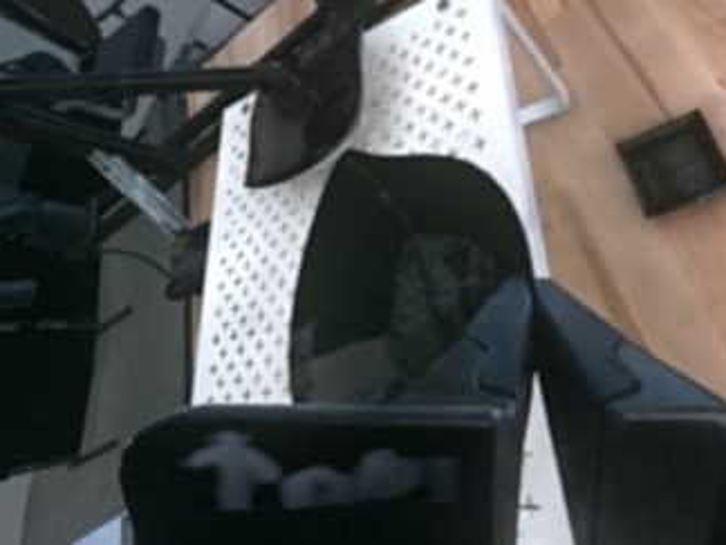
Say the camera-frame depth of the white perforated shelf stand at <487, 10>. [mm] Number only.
185

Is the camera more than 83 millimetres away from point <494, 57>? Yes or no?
Yes

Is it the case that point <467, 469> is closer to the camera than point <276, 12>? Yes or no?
Yes

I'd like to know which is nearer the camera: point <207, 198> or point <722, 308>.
point <722, 308>

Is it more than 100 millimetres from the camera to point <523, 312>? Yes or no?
No

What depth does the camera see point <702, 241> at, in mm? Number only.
226

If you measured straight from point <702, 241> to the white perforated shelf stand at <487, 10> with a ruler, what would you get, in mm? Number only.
206

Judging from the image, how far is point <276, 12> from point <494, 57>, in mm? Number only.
561

